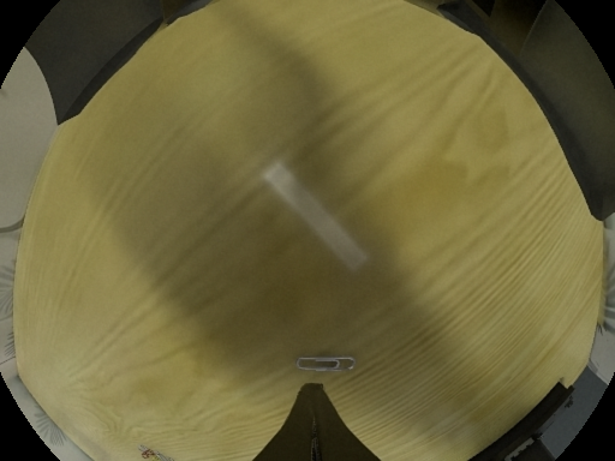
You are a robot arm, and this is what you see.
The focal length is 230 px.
What distance is pixel x=535, y=304 from the robot's fingertips, in cm?
Answer:
15.2
Operator check: pixel x=224, y=384 left or right of TCP?
Answer:
left
I need the distance from the fingertips to pixel x=278, y=4. Give it in cm.
Answer:
17.4
How deep is pixel x=224, y=384 relative to the fingertips, in the gripper's pointing direction, in cm?
Answer:
2.5
